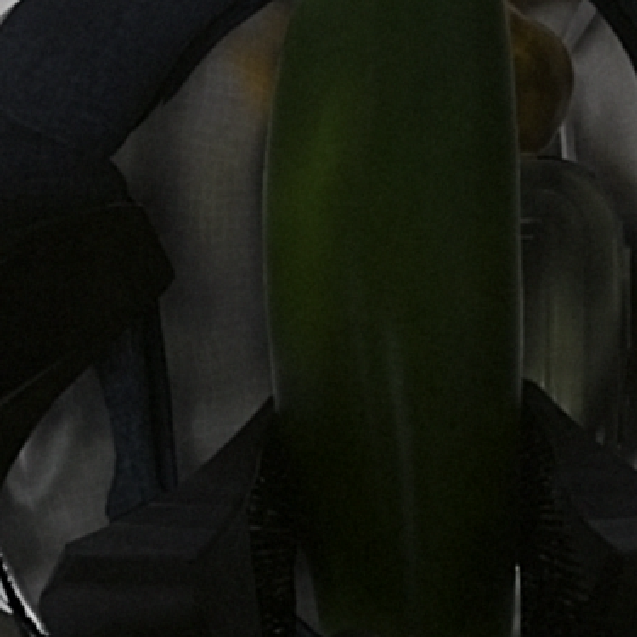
the green cucumber at (415,434) depth:
8.0 centimetres.
camera depth of point (544,260):
16.8 centimetres.
closer one (point (418,145), point (17,510)):
Point (418,145).
depth reading for point (26,133):
11.7 centimetres.
